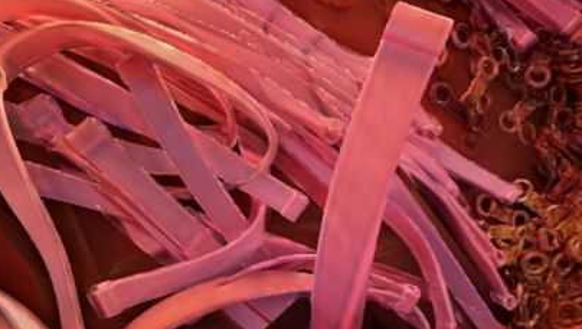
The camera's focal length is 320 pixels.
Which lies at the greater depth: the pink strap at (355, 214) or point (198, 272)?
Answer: point (198, 272)
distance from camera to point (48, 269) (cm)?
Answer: approx. 18.1 centimetres
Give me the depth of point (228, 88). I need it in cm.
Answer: approx. 17.2 centimetres
